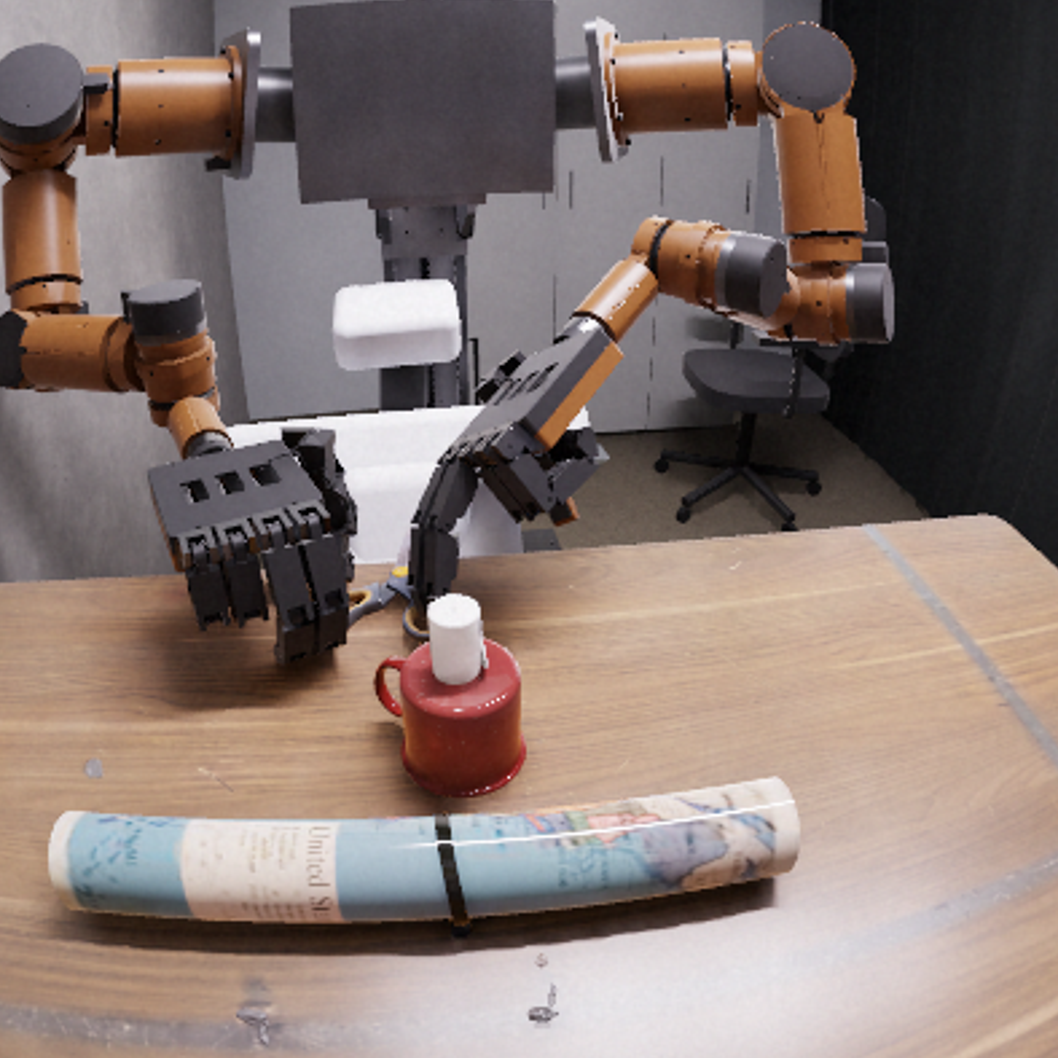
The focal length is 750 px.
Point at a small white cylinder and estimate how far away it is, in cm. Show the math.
Pixel: (457, 618)
Edge pixels: (453, 593), (460, 684)
Apparent span = √((460 − 453)² + (684 − 593)²) = 91 px
Real span ≈ 5.9 cm
Depth = focal length × real span ÷ apparent span = 750 × 5.9 ÷ 91 = 48.6 cm
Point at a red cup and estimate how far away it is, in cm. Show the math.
Pixel: (441, 747)
Edge pixels: (403, 723), (520, 714)
Apparent span = √((520 − 403)² + (723 − 714)²) = 117 px
Real span ≈ 7.8 cm
Depth = focal length × real span ÷ apparent span = 750 × 7.8 ÷ 117 = 50.0 cm
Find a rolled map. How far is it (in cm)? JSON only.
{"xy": [106, 874], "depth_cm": 36.2}
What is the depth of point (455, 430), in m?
1.01
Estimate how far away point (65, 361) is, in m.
0.71
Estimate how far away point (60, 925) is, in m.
0.38
